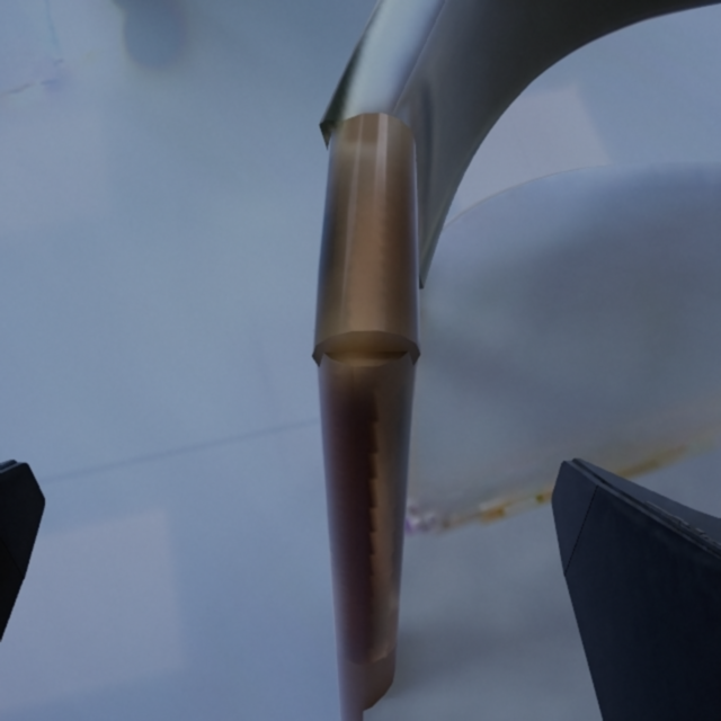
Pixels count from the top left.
Query: How far does the camera sit from the spot at pixel (551,453) in cm?
Result: Estimated at 42.8 cm.
Query: how far away is the spot at pixel (577,646) from the spot at pixel (486,71)
Use cm.
Result: Approximately 26.5 cm.
Query: What's the distance from my viewpoint to the spot at pixel (691,224) in cm?
Result: About 48.5 cm from the camera.
Query: Which is at a greater distance from the camera, the spot at pixel (329,116) or the spot at pixel (577,646)?
Result: It's the spot at pixel (577,646).
